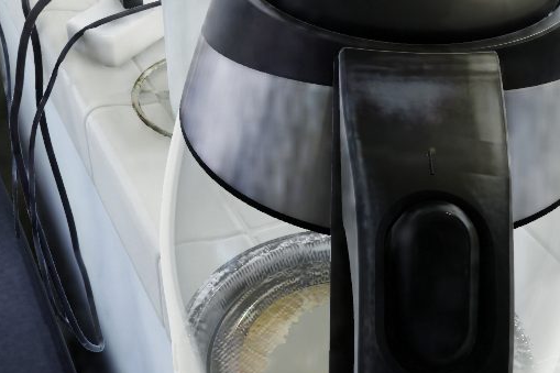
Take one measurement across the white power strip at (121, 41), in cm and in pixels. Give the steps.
Physical span ≈ 2.9 cm
Endpoints: (114, 21), (127, 59)
Apparent span = √((127 − 114)² + (59 − 21)²) = 40 px
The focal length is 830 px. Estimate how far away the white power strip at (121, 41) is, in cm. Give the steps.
Depth = focal length × physical span ÷ apparent span = 830 × 2.9 ÷ 40 = 60.2 cm
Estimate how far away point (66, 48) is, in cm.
60.7
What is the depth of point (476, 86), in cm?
19.9
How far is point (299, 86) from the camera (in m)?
0.215
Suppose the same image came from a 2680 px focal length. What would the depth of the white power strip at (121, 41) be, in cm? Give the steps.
Depth = focal length × physical span ÷ apparent span = 2680 × 2.9 ÷ 40 = 194.3 cm
